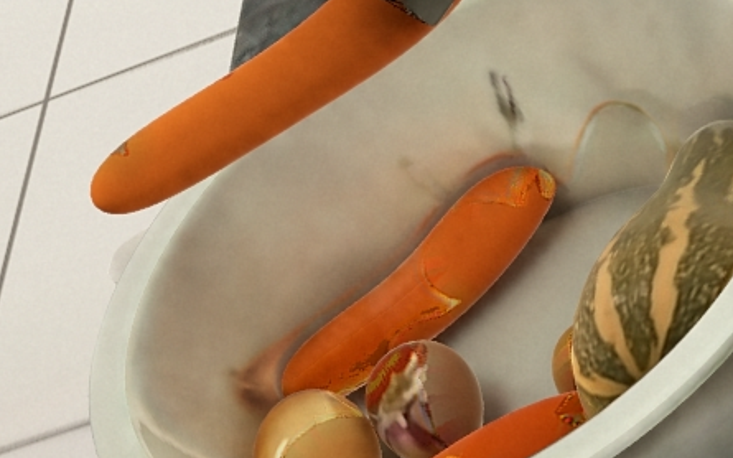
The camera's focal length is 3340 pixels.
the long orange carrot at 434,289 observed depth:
1119 millimetres
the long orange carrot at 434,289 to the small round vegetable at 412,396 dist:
62 millimetres
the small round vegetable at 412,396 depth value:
1066 millimetres
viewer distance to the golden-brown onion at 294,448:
1065 millimetres
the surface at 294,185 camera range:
1120 millimetres
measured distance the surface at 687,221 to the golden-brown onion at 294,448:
155 millimetres
